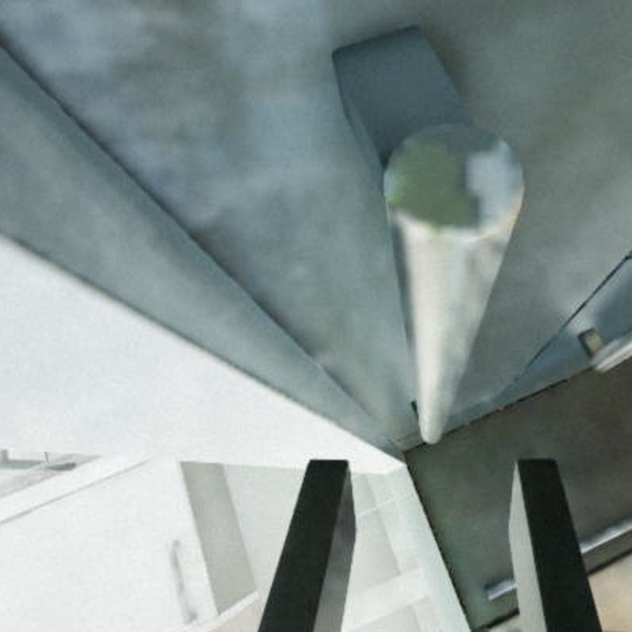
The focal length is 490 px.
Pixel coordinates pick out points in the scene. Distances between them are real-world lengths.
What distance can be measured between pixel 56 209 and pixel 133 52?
0.019 meters

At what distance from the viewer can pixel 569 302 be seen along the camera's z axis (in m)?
0.248

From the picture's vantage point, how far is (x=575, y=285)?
0.711 feet

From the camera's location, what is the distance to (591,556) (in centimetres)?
73.4

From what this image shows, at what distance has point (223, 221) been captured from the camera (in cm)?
9.1

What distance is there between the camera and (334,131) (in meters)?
0.077

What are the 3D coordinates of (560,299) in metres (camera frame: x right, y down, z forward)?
(0.131, -0.010, 0.233)

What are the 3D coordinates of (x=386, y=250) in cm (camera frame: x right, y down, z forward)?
(1.9, -1.7, 12.0)

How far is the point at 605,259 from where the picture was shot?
7.64 inches

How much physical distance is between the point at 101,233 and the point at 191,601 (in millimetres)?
1346

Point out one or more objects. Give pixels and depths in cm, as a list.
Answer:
- cabinet door (92, 590): 129.5 cm

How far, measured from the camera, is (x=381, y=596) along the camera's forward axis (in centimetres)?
110.2

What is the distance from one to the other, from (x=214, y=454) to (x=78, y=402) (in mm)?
82

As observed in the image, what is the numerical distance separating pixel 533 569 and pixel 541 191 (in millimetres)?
89

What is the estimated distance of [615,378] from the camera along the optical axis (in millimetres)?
801
